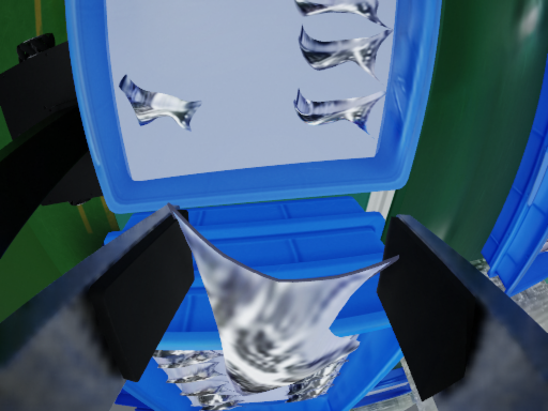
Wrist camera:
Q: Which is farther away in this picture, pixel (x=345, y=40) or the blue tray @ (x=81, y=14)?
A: pixel (x=345, y=40)
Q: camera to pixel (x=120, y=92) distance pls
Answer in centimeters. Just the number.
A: 27.1
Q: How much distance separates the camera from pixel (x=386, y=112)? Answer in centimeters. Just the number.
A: 32.5
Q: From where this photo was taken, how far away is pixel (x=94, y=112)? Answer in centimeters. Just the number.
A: 24.3
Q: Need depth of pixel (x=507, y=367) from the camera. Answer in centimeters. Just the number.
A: 2.3
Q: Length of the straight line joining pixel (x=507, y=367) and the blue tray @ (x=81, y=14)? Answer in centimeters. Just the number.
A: 34.0
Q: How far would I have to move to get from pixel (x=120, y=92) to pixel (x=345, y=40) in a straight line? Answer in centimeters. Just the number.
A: 26.3
